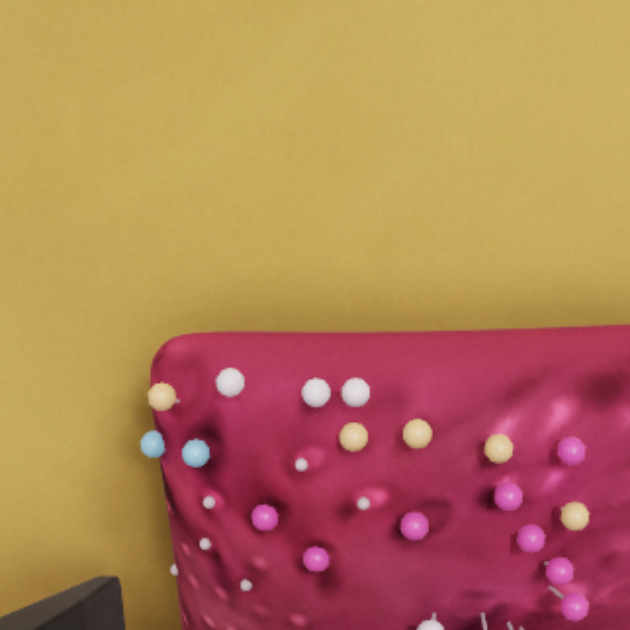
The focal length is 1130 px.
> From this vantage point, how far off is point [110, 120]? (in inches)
~6.2 in
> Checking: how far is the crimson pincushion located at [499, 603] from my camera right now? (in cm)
~15.1 cm
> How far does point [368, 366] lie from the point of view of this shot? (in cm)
~15.0 cm
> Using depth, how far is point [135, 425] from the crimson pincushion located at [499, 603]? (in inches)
~2.6 in
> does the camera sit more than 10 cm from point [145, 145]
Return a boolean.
True
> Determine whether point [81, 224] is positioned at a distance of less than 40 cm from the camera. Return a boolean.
True
